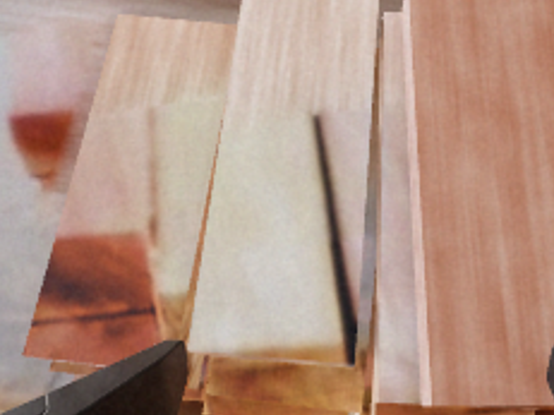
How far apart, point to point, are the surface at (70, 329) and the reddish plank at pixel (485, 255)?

Approx. 7.6 inches

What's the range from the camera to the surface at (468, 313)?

Approx. 6.6 inches

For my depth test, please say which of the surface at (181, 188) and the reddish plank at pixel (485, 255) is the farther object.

The surface at (181, 188)

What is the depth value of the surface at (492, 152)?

Approx. 7.7 inches

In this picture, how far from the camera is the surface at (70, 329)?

Approx. 8.8 inches

